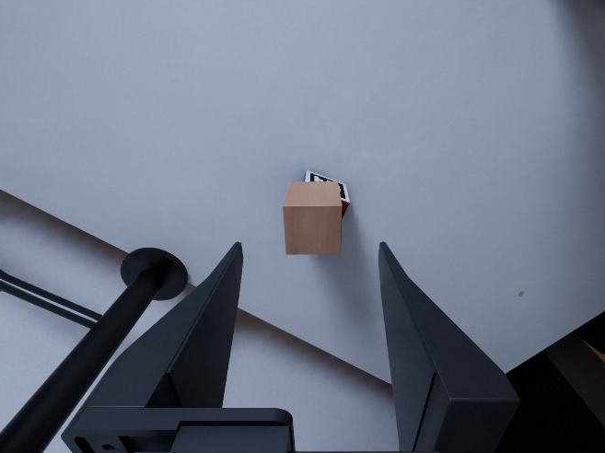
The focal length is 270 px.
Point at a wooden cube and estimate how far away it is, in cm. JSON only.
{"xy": [315, 234], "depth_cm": 18.4}
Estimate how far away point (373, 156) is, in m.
0.25
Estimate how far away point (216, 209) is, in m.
0.27
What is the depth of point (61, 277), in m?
0.34
